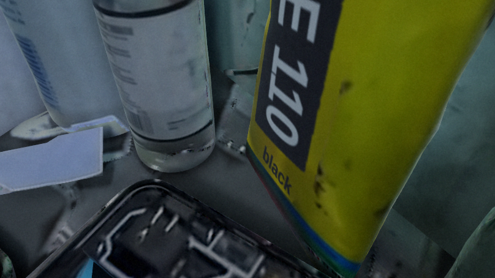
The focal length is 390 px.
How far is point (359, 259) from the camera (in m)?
0.09
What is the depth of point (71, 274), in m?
0.11
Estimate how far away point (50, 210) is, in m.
0.15
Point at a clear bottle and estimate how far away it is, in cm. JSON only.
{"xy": [153, 86], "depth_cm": 12.4}
